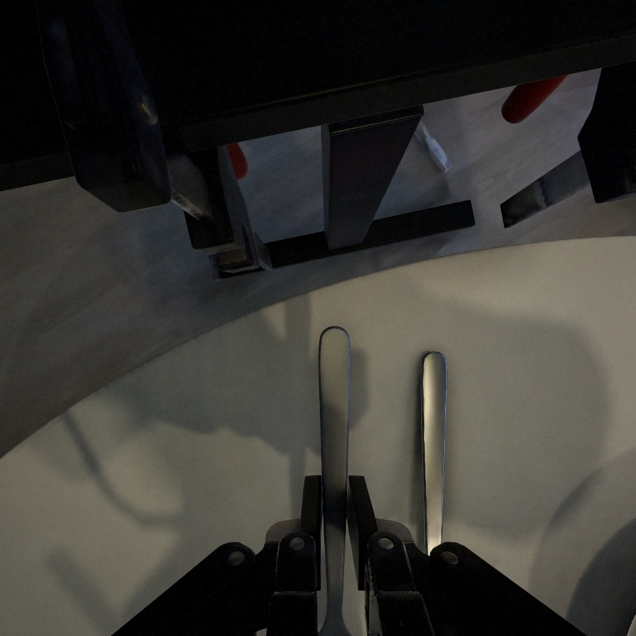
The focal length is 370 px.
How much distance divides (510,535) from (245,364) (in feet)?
0.543

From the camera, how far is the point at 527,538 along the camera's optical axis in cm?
19.5

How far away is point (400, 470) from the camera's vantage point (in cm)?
19.6

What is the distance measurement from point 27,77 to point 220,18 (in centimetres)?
6.4

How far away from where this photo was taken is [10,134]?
117 millimetres

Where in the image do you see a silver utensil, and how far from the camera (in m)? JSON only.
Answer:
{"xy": [335, 499], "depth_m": 0.151}

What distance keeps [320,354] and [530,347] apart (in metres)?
0.119

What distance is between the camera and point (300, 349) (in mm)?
197

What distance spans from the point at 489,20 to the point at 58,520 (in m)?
0.292

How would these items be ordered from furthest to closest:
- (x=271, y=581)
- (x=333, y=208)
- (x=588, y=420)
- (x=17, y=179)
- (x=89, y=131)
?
(x=333, y=208), (x=588, y=420), (x=17, y=179), (x=271, y=581), (x=89, y=131)

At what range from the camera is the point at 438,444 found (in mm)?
188

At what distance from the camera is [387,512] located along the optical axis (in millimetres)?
197

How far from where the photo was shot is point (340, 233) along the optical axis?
701mm

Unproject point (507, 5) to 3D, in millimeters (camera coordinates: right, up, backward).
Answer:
(58, 96, -114)

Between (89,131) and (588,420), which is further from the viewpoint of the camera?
(588,420)

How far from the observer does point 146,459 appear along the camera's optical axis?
0.200m

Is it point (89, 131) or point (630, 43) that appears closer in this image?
point (89, 131)

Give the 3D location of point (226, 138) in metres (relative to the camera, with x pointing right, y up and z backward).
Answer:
(-0.032, 0.063, -0.129)
